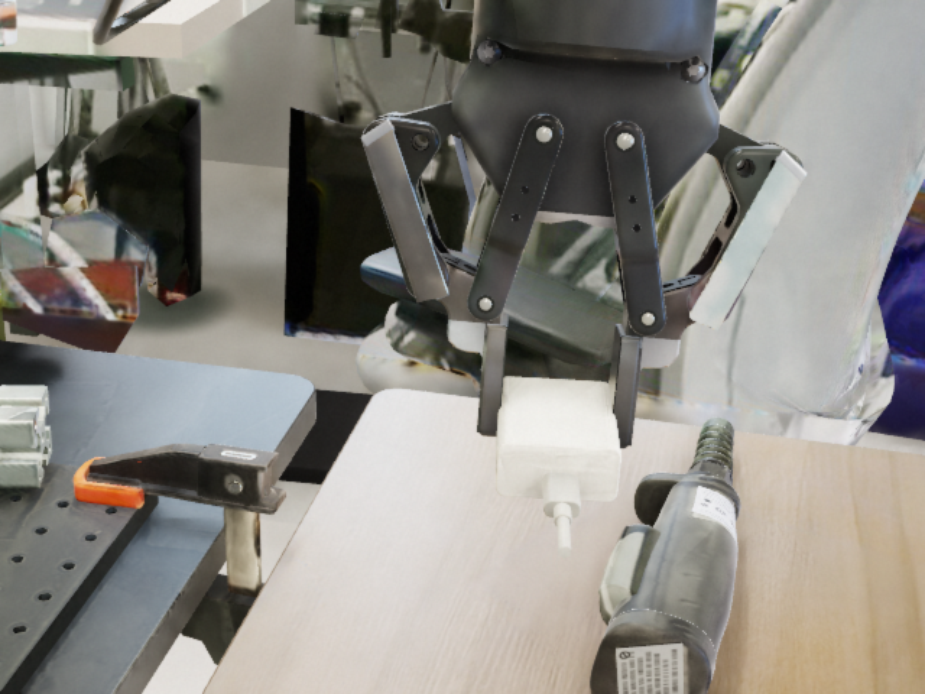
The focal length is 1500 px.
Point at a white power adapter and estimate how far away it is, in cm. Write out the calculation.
Location: (564, 433)
Edges: (496, 464), (619, 471)
Size in the image = sqrt((619 - 496)**2 + (471 - 464)**2) = 123 px
Actual size ~ 3.8 cm
Distance from the camera = focal length * actual size / size in the image = 1500 * 3.8 / 123 = 46.3 cm
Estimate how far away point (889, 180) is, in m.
1.295
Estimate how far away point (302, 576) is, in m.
0.727
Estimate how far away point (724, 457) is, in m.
0.799
